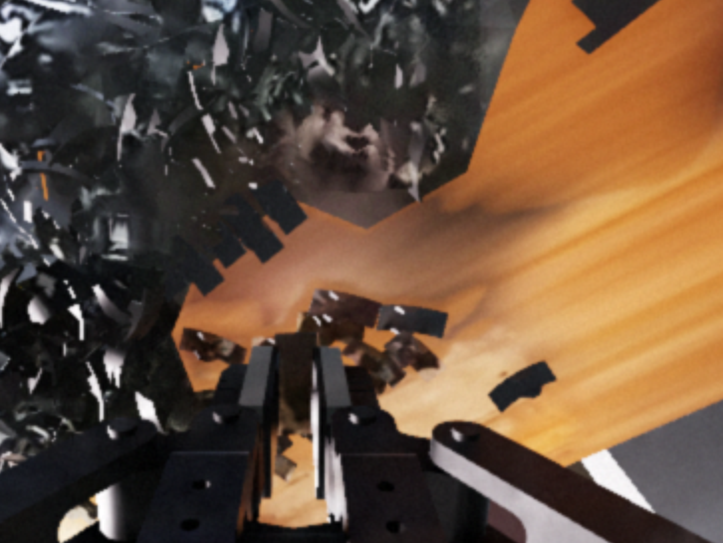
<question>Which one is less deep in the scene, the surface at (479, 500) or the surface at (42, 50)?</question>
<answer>The surface at (479, 500).</answer>
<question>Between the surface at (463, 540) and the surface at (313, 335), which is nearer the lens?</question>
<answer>The surface at (463, 540).</answer>
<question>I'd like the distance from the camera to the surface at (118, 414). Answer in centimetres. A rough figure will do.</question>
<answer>27 centimeters.</answer>
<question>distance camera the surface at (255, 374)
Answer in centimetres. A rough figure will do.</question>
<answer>14 centimeters.</answer>
